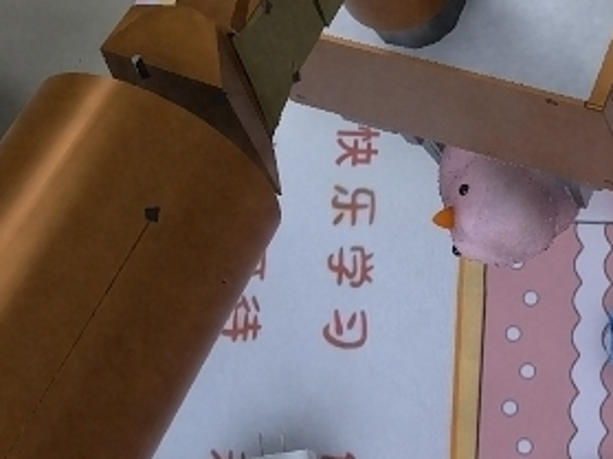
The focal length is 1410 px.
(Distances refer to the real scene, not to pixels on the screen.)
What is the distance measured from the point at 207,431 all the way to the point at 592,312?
22.6cm

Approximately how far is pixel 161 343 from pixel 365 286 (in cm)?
54.3

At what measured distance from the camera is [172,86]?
30.3 centimetres

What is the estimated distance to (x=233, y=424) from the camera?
804 mm

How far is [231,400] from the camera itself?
2.650 ft

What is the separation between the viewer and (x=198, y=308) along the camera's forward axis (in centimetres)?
28.1

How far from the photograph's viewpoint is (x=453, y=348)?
0.80 meters

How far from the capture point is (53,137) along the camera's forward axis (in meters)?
0.28

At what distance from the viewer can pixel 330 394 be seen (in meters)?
0.80

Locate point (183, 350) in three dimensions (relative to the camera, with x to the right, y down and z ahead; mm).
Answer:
(-24, 23, 279)

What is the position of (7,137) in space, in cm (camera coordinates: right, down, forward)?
(-6.0, -1.9, 29.1)

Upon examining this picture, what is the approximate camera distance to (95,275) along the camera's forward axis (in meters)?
0.27

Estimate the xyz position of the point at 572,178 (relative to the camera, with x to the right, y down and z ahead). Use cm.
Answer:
(10.2, -1.9, 53.5)

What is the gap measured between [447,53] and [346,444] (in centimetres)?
36.0

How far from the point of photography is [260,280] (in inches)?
32.43
